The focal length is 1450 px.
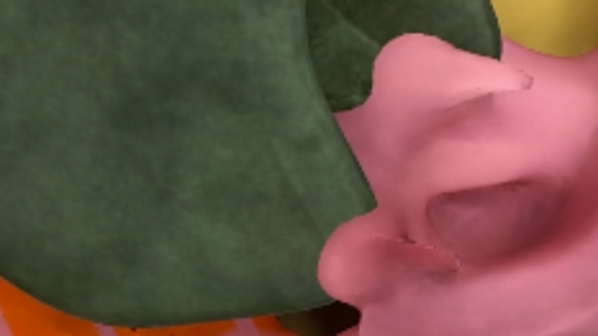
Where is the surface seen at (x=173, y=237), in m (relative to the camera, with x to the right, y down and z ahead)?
(-0.018, 0.010, 0.207)

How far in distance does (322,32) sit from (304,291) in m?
0.038

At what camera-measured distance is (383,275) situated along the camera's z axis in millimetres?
207

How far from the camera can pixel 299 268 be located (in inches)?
8.20

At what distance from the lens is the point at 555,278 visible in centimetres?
20.6

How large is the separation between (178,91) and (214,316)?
35mm

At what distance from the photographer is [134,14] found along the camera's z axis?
0.197 m

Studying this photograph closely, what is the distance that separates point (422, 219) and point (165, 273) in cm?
3.9

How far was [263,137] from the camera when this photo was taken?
200 millimetres

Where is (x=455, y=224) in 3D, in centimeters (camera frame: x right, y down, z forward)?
(2.5, 0.9, 23.0)

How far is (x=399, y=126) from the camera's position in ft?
0.701

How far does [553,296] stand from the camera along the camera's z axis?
0.206m

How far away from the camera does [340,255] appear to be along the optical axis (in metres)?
0.206

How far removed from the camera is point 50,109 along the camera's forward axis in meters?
0.205

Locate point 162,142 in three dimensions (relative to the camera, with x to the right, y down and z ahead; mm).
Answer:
(-19, -4, 202)
